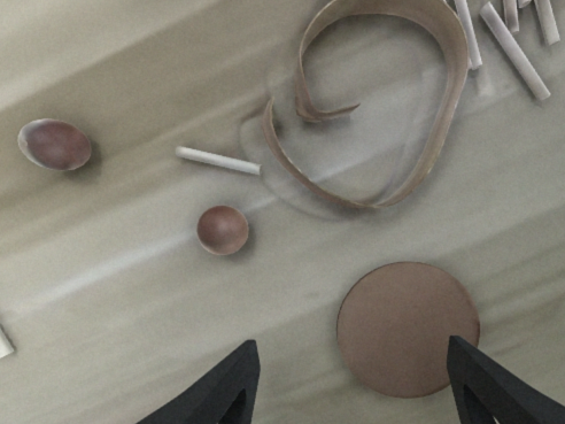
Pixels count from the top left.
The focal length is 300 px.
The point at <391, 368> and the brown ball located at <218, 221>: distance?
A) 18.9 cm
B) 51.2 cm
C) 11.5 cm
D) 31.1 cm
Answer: C
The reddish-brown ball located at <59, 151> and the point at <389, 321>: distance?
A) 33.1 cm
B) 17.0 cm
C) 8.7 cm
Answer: B
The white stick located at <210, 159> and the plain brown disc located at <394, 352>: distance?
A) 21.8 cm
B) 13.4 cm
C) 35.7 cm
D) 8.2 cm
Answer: B
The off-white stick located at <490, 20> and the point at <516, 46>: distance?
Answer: 1.6 cm
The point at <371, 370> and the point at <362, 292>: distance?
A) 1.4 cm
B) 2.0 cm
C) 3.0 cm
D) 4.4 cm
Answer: D
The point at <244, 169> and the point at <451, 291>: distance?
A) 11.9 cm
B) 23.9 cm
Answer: A
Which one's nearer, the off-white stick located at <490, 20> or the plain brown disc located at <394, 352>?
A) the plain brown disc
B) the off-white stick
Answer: B
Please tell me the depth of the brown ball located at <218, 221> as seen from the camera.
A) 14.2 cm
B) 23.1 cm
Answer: A
